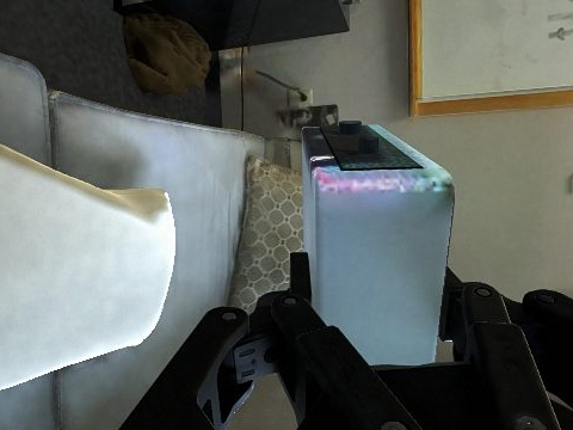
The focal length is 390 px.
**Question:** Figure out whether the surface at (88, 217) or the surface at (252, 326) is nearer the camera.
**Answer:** surface at (252, 326)

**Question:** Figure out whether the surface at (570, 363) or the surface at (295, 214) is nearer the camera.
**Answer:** surface at (570, 363)

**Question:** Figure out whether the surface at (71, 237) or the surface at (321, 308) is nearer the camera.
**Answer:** surface at (321, 308)

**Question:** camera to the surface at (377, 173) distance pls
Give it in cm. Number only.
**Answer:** 12.5

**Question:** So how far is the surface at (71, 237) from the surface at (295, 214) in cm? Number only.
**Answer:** 76.8

